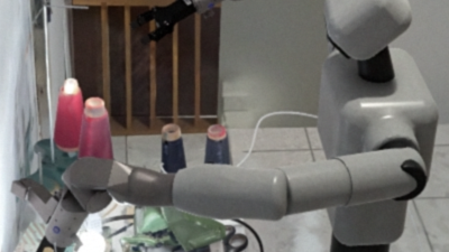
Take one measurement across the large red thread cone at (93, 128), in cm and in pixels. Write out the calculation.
True size ≈ 6.4 cm
Endpoints: (80, 128), (109, 128)
Size in pixels = 109 - 80 = 29 px
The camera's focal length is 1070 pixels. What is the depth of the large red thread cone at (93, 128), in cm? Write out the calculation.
Distance = focal length · true size / size in pixels = 1070 · 6.4 / 29 = 236.1 cm
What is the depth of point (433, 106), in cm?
207.6
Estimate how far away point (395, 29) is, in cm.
201.1
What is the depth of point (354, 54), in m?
2.043
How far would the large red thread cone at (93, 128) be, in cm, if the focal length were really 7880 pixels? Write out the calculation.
Distance = focal length · true size / size in pixels = 7880 · 6.4 / 29 = 1739.0 cm
